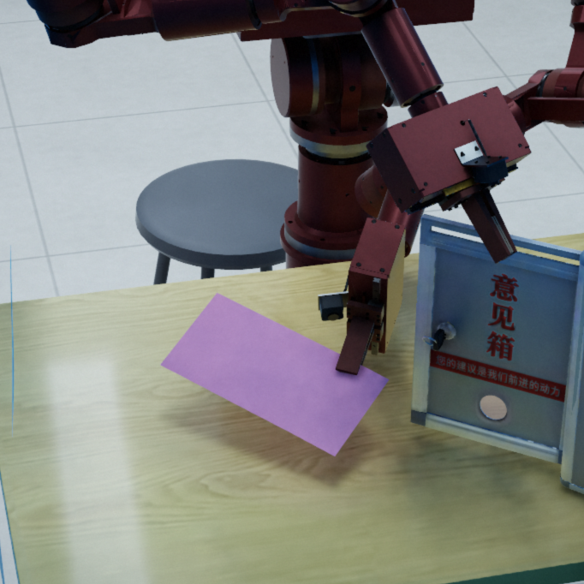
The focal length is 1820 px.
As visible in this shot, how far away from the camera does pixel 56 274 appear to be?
3648 mm

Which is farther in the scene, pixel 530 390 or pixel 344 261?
pixel 344 261

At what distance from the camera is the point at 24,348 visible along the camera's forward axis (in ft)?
6.843

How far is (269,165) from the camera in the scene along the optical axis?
3.062 metres

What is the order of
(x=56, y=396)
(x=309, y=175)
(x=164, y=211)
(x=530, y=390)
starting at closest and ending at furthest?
(x=530, y=390) → (x=56, y=396) → (x=309, y=175) → (x=164, y=211)

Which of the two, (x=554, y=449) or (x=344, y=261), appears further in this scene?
(x=344, y=261)

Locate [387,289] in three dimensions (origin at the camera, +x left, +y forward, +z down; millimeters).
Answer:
(-100, 1905, -2)

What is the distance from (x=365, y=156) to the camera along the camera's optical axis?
7.693 ft

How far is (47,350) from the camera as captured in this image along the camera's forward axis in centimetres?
208.3

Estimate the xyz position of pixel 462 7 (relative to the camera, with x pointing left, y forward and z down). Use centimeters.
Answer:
(-20.3, 216.5, -33.9)

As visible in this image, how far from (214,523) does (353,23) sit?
25.67 inches

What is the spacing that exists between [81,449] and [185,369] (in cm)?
13.8

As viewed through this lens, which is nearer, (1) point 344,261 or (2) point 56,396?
(2) point 56,396

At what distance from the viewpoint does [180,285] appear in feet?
7.234

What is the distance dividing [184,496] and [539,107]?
2.289 feet

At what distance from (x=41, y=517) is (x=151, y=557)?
0.129m

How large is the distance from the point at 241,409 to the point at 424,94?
0.449 m

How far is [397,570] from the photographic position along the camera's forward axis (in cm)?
176.0

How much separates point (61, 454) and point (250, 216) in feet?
3.452

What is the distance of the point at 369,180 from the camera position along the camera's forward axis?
2098mm

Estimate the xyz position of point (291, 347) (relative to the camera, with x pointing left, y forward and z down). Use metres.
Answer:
(0.000, 1.929, 0.059)

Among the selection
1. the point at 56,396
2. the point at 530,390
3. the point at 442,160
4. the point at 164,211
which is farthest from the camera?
the point at 164,211

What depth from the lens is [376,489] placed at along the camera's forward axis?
1.868m
